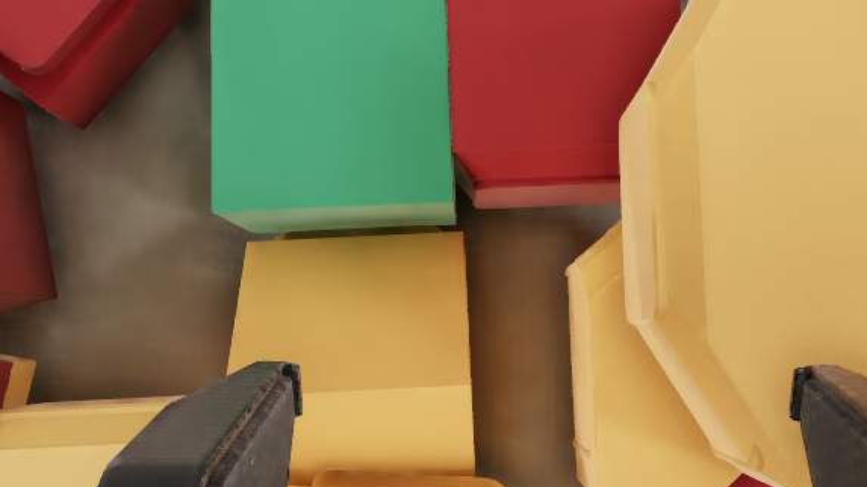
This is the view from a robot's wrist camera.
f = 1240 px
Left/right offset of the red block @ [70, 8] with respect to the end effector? Left 64 mm.
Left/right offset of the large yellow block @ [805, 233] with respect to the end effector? Right 28 mm.
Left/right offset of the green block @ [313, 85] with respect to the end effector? Left 28 mm.
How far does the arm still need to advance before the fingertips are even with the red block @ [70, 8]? 74 mm.
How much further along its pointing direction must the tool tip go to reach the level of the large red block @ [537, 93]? 60 mm.
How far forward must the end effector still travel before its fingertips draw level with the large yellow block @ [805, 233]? 22 mm.
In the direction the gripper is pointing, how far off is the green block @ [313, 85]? 60 mm.
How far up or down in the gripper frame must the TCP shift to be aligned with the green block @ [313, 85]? Up 2 mm.
